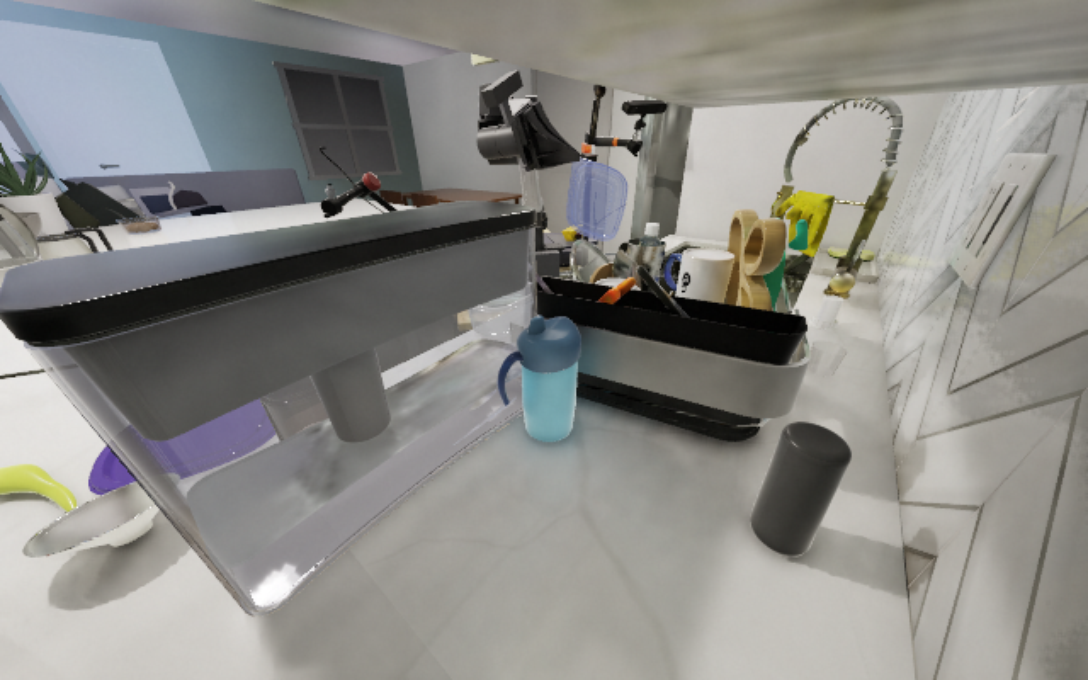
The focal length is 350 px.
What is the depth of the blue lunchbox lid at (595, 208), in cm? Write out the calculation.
Physical size ≈ 15.2 cm
Opposite edges: (591, 237), (602, 163)
Size in the image = √((602 − 591)² + (237 − 163)²) = 75 px
Depth = focal length × physical size ÷ size in the image = 350 × 15.2 ÷ 75 = 70.9 cm
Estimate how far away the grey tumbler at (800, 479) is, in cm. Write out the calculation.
Physical size ≈ 11.8 cm
Opposite edges: (770, 548), (824, 427)
Size in the image = √((824 − 770)² + (548 − 427)²) = 133 px
Depth = focal length × physical size ÷ size in the image = 350 × 11.8 ÷ 133 = 31.1 cm
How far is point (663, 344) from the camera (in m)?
0.38
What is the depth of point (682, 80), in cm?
25.4
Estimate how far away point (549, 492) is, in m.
0.37
